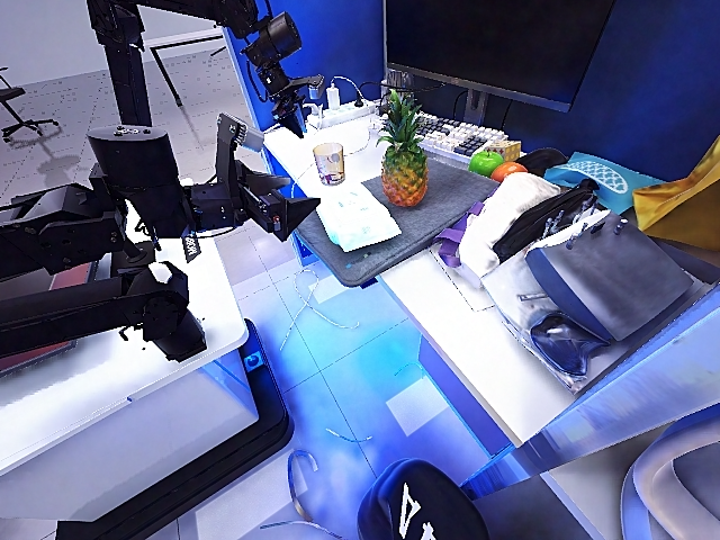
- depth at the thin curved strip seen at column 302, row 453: 97.2 cm.
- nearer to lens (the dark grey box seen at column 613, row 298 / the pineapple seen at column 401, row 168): The dark grey box.
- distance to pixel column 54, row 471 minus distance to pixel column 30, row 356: 18.9 cm.
